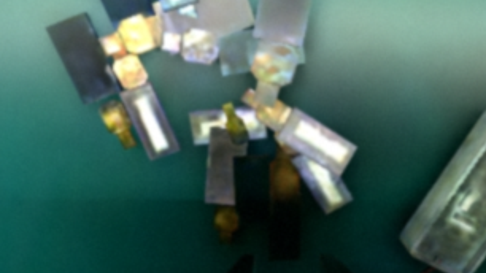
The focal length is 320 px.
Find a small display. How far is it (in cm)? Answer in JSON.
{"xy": [289, 213], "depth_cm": 11.8}
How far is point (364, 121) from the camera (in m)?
0.11
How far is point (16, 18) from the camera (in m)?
0.10
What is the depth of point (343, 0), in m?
0.10
